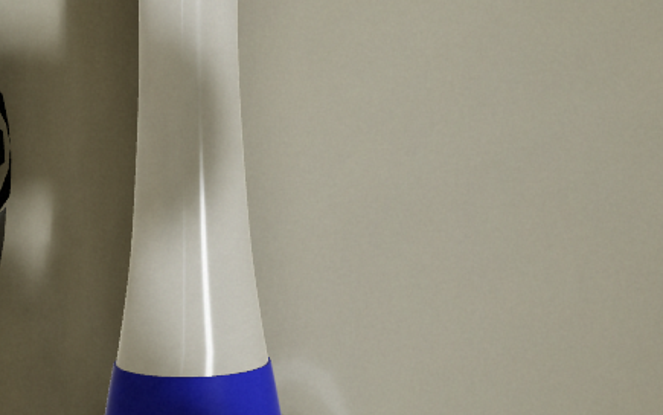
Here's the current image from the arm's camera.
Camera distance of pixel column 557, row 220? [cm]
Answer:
18.1 cm
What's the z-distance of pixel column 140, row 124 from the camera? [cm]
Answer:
13.6 cm
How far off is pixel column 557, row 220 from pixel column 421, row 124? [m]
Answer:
0.029 m
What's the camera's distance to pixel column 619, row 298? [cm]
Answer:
17.9 cm
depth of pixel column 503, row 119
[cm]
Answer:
18.0 cm
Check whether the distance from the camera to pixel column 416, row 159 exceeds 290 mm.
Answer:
no
